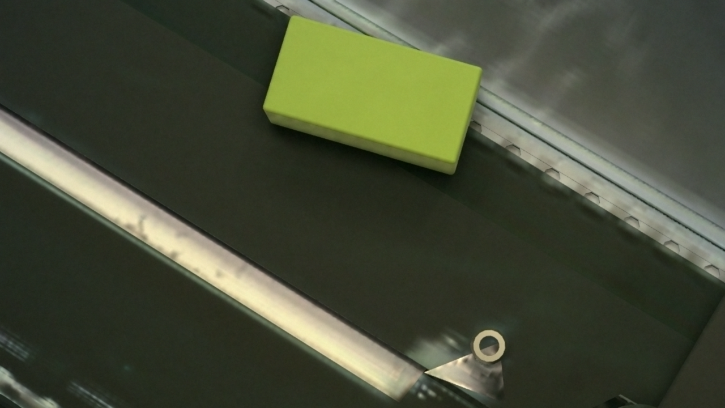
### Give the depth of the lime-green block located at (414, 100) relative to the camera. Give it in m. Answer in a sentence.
The lime-green block located at (414, 100) sits 0.374 m from the camera.

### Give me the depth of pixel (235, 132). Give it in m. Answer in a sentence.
From the lens, pixel (235, 132) is about 0.393 m away.

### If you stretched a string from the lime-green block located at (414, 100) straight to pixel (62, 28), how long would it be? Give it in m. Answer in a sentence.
The direct distance between the lime-green block located at (414, 100) and pixel (62, 28) works out to 0.095 m.

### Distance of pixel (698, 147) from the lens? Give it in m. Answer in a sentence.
From where the picture was taken, pixel (698, 147) is about 0.393 m away.

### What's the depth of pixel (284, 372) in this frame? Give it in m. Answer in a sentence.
Measured from the camera, pixel (284, 372) is 0.389 m away.

